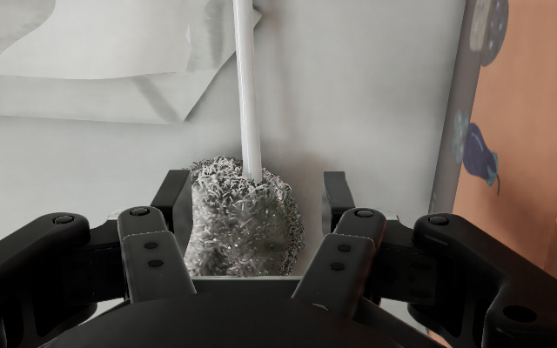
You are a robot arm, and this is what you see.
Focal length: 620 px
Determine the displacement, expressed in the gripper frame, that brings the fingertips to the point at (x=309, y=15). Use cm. To get to the point at (x=309, y=15): 2.1cm right, 5.4cm up and 8.2cm forward.
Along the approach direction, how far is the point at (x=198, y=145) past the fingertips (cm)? 8.3cm or so.
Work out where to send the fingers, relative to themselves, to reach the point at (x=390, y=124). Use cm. 5.9cm right, 0.5cm up and 8.2cm forward in the hand's frame.
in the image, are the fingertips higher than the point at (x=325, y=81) No.
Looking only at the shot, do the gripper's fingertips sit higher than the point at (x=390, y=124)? No.
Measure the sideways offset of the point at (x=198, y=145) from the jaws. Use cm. It comes to 3.0cm left.
